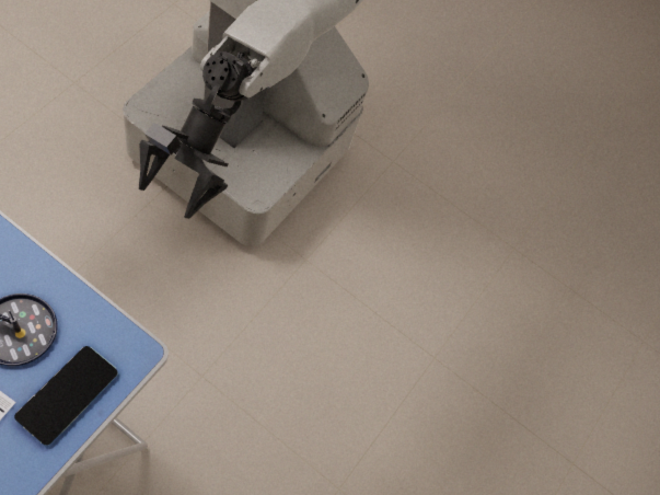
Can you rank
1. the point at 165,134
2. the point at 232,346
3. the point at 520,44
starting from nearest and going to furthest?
the point at 165,134 < the point at 232,346 < the point at 520,44

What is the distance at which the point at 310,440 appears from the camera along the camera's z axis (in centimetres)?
209.1

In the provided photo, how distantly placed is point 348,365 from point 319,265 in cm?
30.1

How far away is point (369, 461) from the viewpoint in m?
2.10

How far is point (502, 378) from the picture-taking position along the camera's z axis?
226.6 centimetres

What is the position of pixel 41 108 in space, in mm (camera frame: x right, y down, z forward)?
(-860, -412, 2385)

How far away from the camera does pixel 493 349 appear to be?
90.54 inches

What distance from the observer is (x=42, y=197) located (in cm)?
225.8

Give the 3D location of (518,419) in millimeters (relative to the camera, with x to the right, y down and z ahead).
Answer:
(505, 463, 2220)

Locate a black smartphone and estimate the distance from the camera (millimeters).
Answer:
[77, 377], 1294 millimeters

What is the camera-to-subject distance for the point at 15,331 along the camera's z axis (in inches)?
51.53

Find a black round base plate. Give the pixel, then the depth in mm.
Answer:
[41, 327], 1324 mm

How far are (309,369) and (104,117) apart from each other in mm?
975

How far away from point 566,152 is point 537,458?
101.1cm

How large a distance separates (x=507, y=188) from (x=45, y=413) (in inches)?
66.69

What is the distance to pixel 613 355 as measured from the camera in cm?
236.1

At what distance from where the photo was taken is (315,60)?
82.93 inches

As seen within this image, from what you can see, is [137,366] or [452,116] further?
[452,116]

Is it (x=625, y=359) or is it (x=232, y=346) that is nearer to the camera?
(x=232, y=346)
